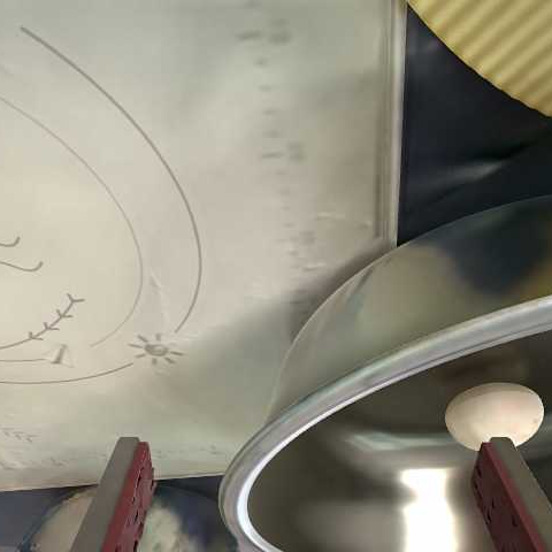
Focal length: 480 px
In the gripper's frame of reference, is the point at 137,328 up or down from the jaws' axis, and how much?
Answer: Move 5.9 centimeters down.
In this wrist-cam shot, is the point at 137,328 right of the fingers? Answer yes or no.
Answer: No
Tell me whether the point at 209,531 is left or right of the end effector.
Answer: I'm going with left.
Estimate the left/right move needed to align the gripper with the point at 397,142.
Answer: Looks like 4.0 centimeters right.
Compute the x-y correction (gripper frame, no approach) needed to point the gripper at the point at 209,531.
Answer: Move 7.7 centimeters left and 32.8 centimeters down.
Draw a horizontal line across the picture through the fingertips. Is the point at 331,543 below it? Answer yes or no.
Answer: Yes.
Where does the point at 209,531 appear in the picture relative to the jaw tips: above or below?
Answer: In the picture, the point at 209,531 is below the jaw tips.
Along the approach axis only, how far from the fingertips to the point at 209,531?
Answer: Still 20.8 centimeters.
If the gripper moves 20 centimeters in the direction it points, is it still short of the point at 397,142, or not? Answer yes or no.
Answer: No
